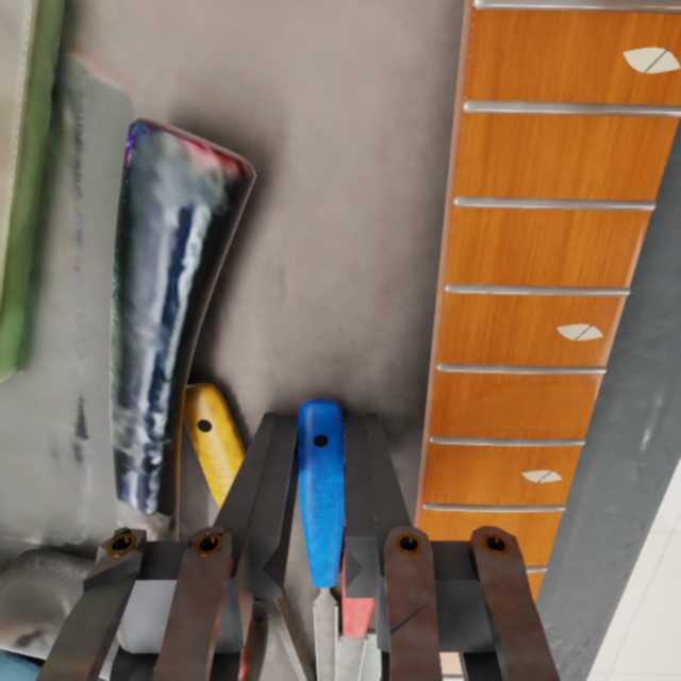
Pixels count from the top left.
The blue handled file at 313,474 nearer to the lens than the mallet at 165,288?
Nope.

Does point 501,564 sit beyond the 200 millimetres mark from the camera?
Nope.

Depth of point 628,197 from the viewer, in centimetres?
It's about 10.5 centimetres away.

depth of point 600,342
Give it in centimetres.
Close to 12.0 centimetres.

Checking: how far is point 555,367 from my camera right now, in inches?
I'd estimate 4.8 inches.

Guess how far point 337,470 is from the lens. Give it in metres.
Point 337,470 sits about 0.159 metres away.

